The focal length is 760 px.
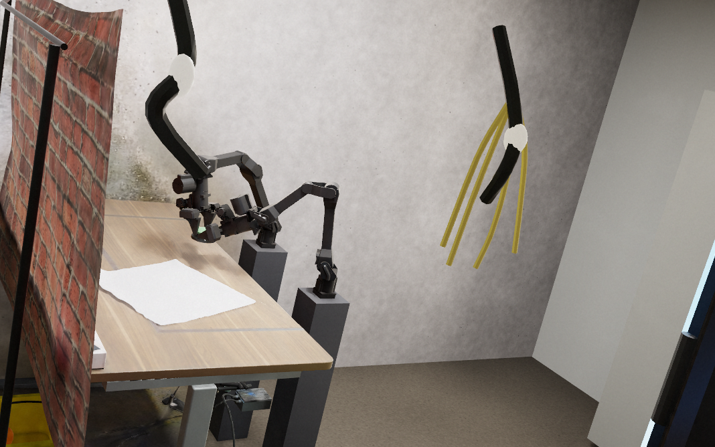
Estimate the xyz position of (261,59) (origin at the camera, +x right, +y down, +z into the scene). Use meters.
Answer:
(-0.431, -0.737, 3.391)

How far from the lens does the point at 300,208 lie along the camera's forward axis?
3.749 metres

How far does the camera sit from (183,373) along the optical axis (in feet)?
6.483

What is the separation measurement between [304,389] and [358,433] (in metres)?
0.942

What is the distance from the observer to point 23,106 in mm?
2576

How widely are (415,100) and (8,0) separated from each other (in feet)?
6.557

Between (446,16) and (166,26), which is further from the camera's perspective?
(446,16)

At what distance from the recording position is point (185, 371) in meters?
1.977

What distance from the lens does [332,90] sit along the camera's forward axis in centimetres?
362.5

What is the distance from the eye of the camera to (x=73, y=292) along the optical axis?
181.5cm

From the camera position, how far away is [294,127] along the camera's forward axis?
11.769 ft

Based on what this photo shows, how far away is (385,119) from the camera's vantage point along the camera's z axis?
3833mm

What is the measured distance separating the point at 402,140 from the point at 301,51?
0.760 m

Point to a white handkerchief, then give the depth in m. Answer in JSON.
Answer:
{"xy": [166, 301], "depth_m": 2.351}

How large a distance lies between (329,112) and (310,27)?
0.416m

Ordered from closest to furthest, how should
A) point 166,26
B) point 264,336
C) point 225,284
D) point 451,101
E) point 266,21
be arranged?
point 264,336, point 225,284, point 166,26, point 266,21, point 451,101

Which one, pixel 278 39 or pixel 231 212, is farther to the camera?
pixel 278 39

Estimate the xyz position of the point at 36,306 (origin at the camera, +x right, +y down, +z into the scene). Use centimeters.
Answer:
(-93.2, 24.0, 221.4)
